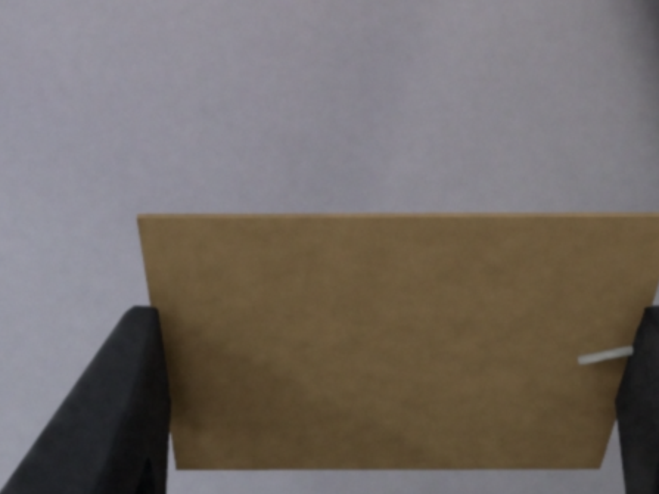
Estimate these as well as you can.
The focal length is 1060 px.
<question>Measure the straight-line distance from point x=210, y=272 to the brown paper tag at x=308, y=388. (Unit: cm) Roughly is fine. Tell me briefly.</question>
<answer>My estimate is 2 cm.</answer>
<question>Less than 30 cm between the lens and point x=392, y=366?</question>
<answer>yes</answer>
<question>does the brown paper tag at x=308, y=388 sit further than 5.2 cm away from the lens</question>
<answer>yes</answer>
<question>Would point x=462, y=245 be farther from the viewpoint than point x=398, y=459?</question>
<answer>no</answer>
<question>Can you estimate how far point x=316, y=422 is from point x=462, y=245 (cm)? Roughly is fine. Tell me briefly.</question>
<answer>Close to 3 cm.</answer>
